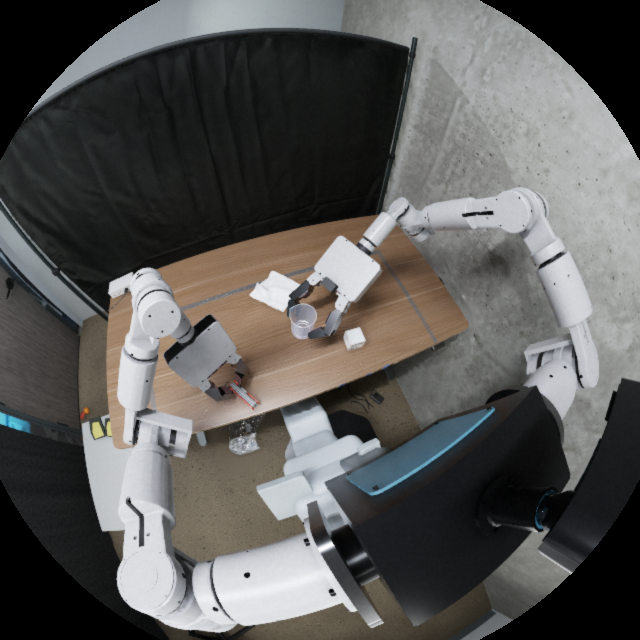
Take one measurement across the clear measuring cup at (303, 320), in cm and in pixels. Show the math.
Physical span ~ 10.3 cm
Edges: (303, 304), (303, 339)
Apparent span = 339 - 304 = 35 px
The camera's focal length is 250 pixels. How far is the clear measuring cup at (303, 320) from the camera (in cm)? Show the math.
Depth = focal length * physical span / apparent span = 250 * 10.3 / 35 = 73.6 cm
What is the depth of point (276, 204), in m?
0.955
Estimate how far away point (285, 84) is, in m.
0.528
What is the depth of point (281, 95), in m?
0.559
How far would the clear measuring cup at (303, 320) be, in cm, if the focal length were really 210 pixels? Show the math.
Depth = focal length * physical span / apparent span = 210 * 10.3 / 35 = 61.8 cm
